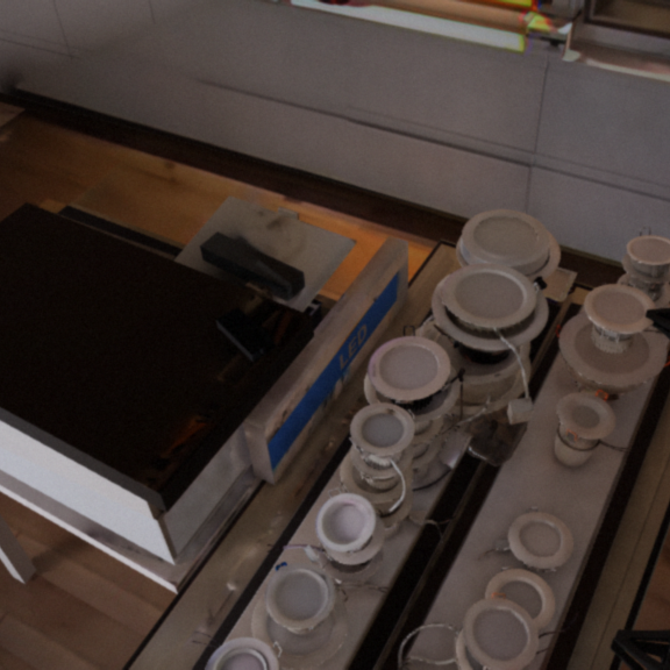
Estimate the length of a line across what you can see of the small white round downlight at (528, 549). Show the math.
Real size ≈ 8.7 cm
Edge pixels: (508, 530), (552, 572)
Size in the image = sqrt((552 - 508)^2 + (572 - 530)^2) = 61 px
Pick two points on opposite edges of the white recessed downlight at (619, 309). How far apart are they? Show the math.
Real size ≈ 10.6 cm
Edge pixels: (613, 284), (630, 348)
Size in the image = sqrt((630 - 613)^2 + (348 - 284)^2) = 66 px
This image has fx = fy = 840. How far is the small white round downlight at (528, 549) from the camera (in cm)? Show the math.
Distance = focal length * real size / size in the image = 840 * 8.7 / 61 = 119.8 cm
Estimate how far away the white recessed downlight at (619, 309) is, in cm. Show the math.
Distance = focal length * real size / size in the image = 840 * 10.6 / 66 = 134.9 cm
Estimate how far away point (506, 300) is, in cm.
127.5
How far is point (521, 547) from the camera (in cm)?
122.5
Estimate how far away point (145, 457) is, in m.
1.138
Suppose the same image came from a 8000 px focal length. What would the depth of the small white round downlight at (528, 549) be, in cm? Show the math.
Distance = focal length * real size / size in the image = 8000 * 8.7 / 61 = 1141.0 cm
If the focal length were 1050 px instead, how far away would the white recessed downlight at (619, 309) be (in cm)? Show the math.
Distance = focal length * real size / size in the image = 1050 * 10.6 / 66 = 168.6 cm
